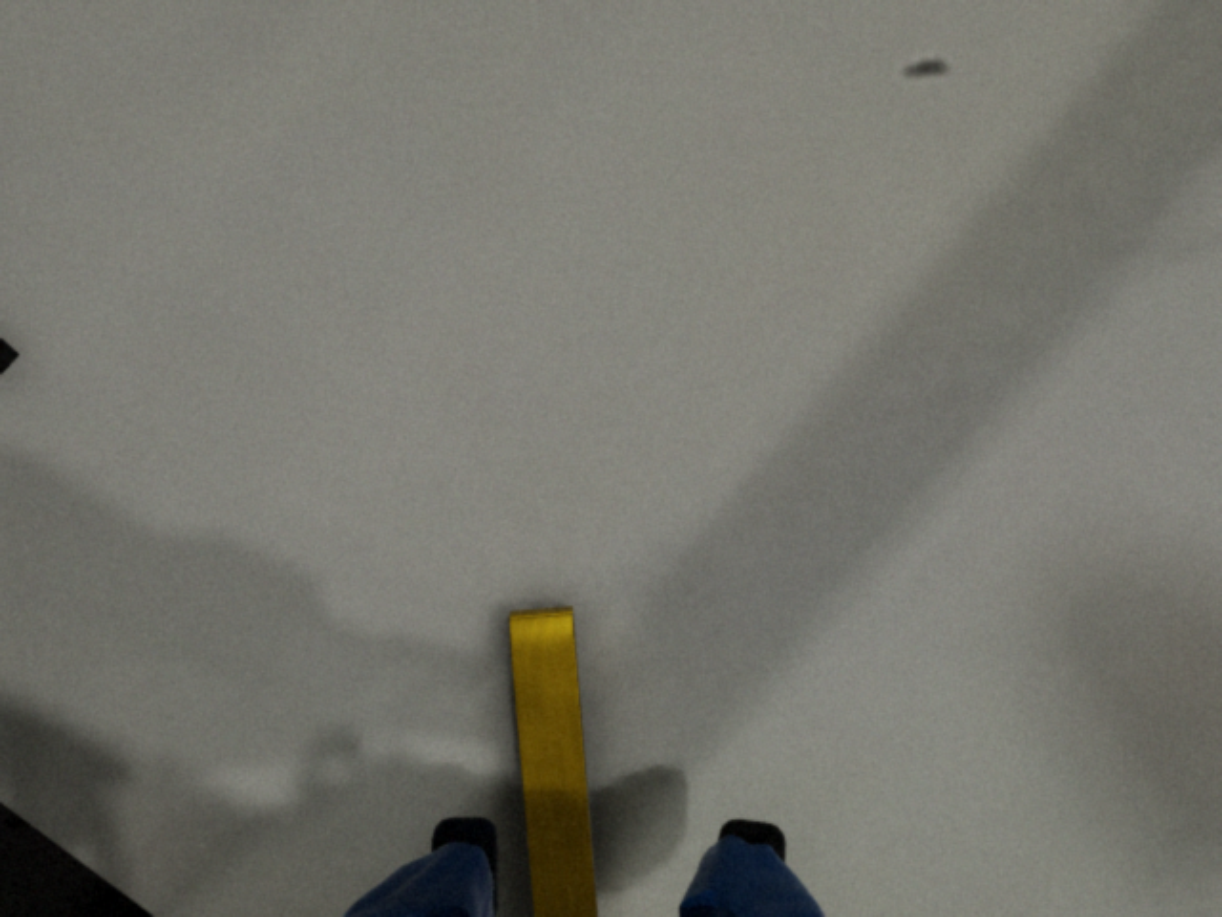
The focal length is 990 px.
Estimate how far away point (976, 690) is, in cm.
21.1
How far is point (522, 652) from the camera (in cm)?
19.8
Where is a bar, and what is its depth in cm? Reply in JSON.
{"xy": [548, 658], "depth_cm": 19.9}
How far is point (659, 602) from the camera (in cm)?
20.7
